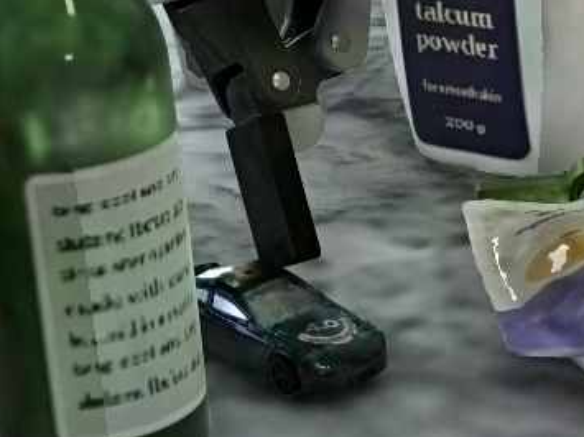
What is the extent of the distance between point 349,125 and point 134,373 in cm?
26.3

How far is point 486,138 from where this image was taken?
0.61 metres

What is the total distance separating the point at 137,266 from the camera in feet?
1.39

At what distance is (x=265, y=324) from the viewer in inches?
19.19

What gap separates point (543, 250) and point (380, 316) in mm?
52

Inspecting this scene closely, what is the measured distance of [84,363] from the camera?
1.393ft

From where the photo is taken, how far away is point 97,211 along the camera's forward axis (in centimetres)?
41.5

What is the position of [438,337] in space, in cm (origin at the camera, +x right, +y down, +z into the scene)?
(3.5, 2.9, 50.7)

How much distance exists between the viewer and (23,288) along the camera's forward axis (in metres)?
0.42

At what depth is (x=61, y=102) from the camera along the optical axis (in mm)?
406

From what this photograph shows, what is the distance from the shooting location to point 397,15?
0.62 metres

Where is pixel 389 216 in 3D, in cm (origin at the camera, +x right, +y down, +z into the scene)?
(2.8, -0.1, 59.2)

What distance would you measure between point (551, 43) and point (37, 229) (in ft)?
0.72
